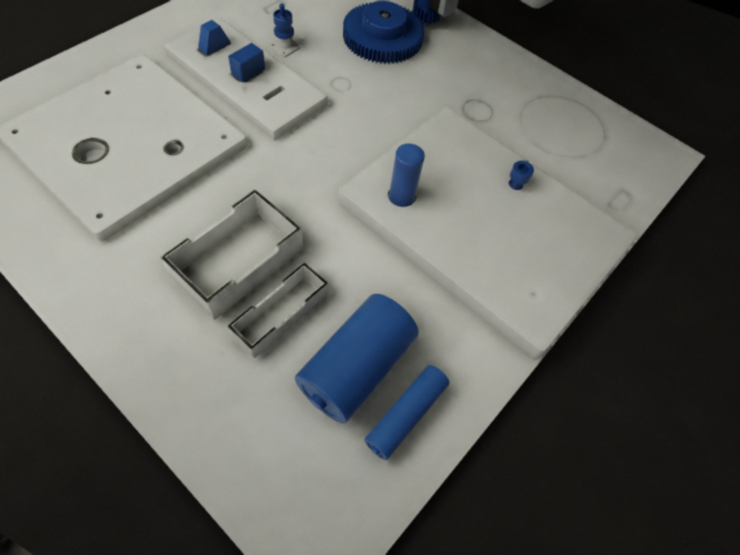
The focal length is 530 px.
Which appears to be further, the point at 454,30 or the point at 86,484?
the point at 454,30

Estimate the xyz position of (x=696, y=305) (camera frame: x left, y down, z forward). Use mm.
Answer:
(-197, 17, 319)

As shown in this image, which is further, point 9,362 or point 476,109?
point 476,109

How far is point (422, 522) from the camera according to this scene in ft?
0.81

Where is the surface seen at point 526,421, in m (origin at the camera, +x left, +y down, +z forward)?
(-0.082, 0.075, 0.275)

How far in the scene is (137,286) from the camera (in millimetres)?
290

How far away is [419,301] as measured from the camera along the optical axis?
0.30 meters

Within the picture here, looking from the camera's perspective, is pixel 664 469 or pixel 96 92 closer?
pixel 664 469

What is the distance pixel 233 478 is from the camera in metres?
0.24

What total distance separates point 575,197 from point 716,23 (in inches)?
11.35

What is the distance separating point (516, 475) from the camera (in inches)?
10.29

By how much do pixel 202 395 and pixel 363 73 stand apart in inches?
10.17

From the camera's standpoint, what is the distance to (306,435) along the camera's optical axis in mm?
257

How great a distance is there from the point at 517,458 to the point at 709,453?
10.2 cm

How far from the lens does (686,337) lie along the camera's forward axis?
0.31 meters

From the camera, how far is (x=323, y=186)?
335 millimetres

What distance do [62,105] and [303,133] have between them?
0.512ft
